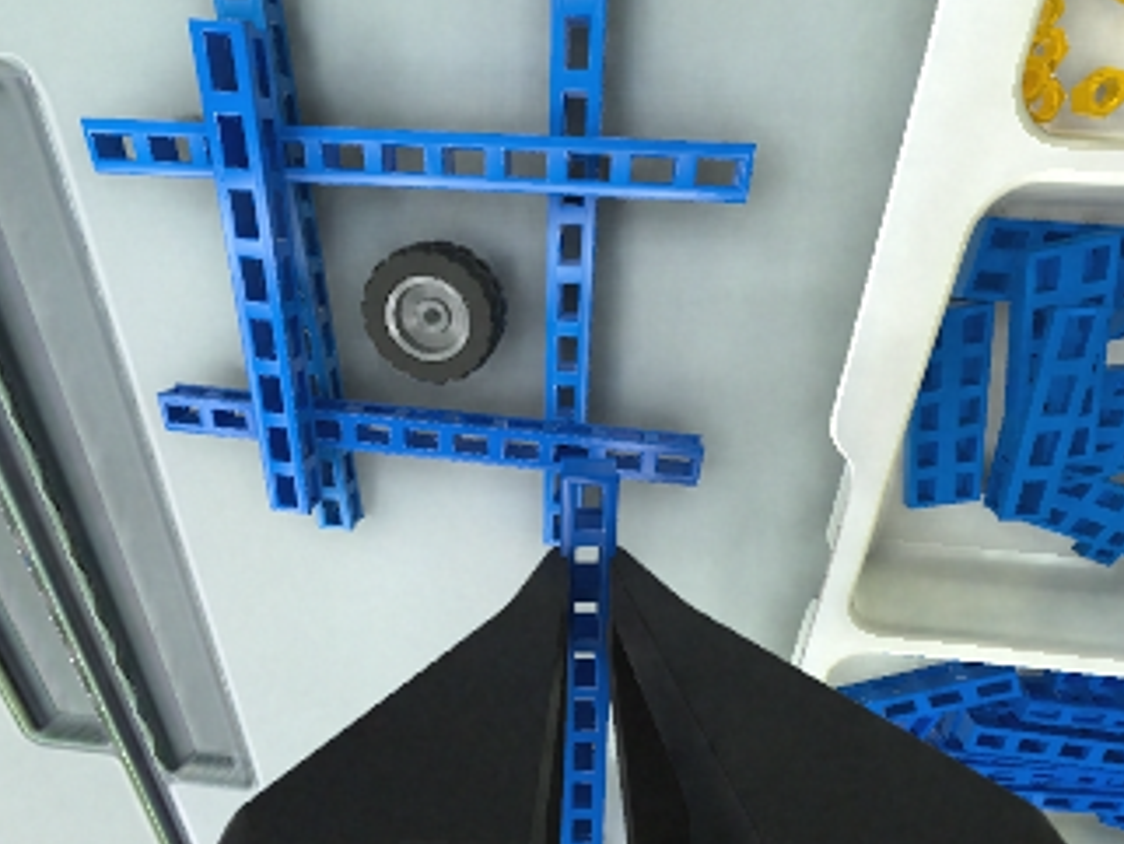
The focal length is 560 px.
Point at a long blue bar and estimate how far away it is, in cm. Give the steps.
Pixel: (271, 281)
Edge pixels: (227, 21), (309, 514)
Apparent span = sqrt((309 - 227)**2 + (514 - 21)**2) = 500 px
Actual span ~ 9.6 cm
Distance = focal length * actual span / apparent span = 560 * 9.6 / 500 = 10.8 cm
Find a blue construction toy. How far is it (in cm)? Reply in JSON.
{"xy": [1101, 509], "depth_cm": 13.0}
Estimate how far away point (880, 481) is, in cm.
11.0
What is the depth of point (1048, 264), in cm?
10.9
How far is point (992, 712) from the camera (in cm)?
15.8
